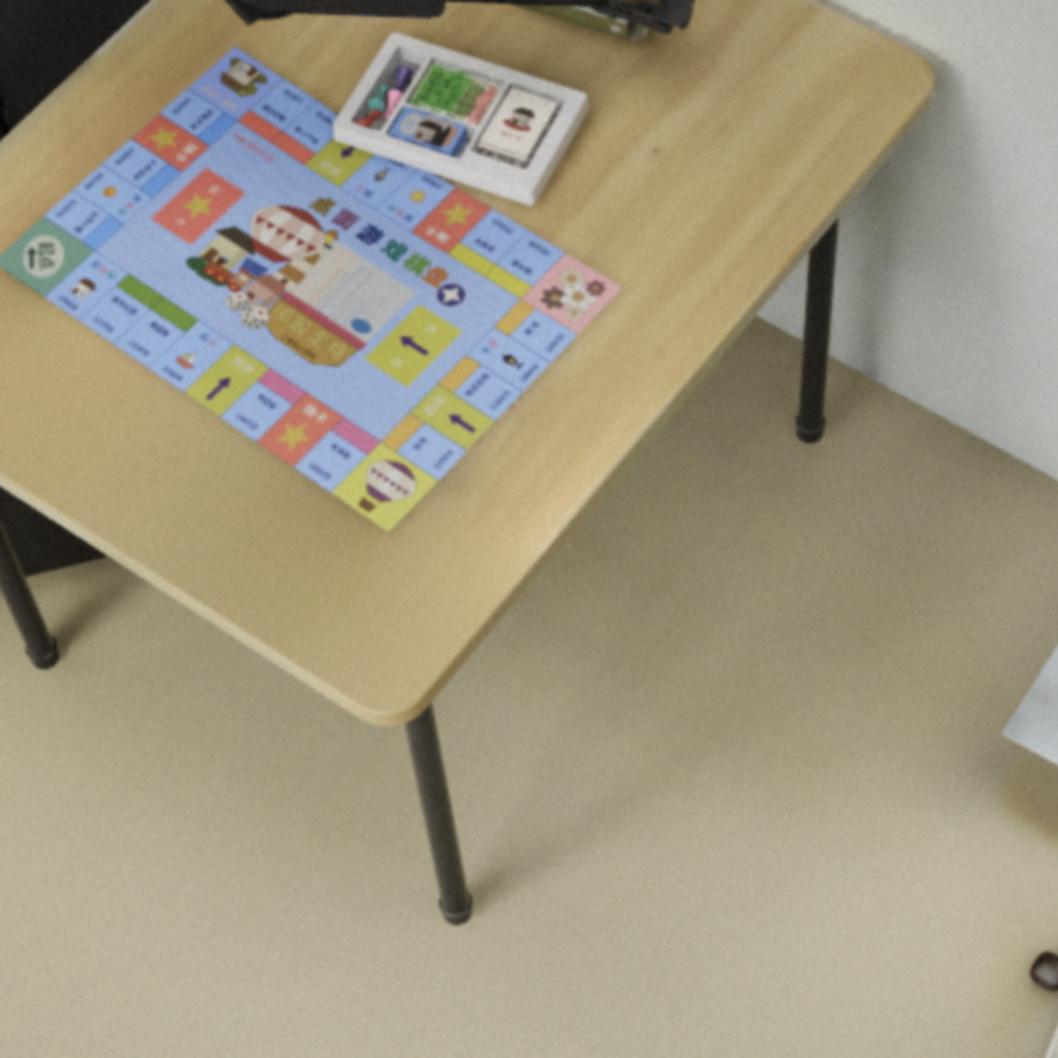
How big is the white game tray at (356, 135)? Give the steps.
True size ≈ 18.4 cm
Edges: (359, 83), (564, 151)
Size in the image = √((564 - 359)² + (151 - 83)²) = 216 px
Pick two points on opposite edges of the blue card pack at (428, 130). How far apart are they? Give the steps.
True size ≈ 6.0 cm
Edges: (396, 120), (465, 143)
Size in the image = √((465 - 396)² + (143 - 120)²) = 73 px
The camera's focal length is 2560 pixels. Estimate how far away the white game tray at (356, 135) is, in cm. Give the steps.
Distance = focal length × true size / size in the image = 2560 × 18.4 / 216 = 218.1 cm
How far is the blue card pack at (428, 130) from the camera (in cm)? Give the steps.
Distance = focal length × true size / size in the image = 2560 × 6.0 / 73 = 210.4 cm
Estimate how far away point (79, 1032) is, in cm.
224.3
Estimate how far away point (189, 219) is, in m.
2.060
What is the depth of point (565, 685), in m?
2.419
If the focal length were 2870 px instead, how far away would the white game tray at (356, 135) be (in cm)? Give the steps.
Distance = focal length × true size / size in the image = 2870 × 18.4 / 216 = 244.5 cm
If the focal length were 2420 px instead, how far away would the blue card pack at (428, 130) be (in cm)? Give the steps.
Distance = focal length × true size / size in the image = 2420 × 6.0 / 73 = 198.9 cm
